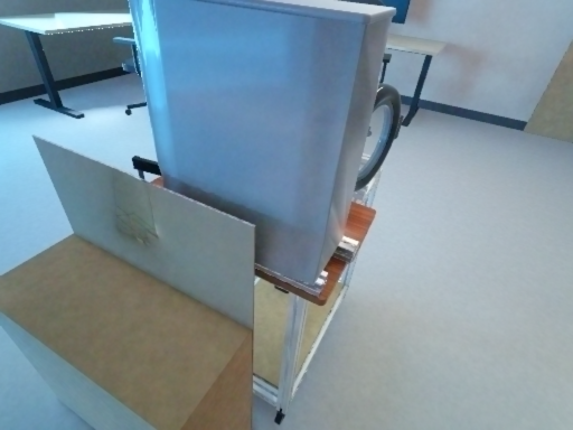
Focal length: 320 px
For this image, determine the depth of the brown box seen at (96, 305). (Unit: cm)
Roughly 77 centimetres.
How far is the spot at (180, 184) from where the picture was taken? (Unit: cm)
Roughly 67 centimetres.
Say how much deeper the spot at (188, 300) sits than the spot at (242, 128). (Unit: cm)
Roughly 29 centimetres.
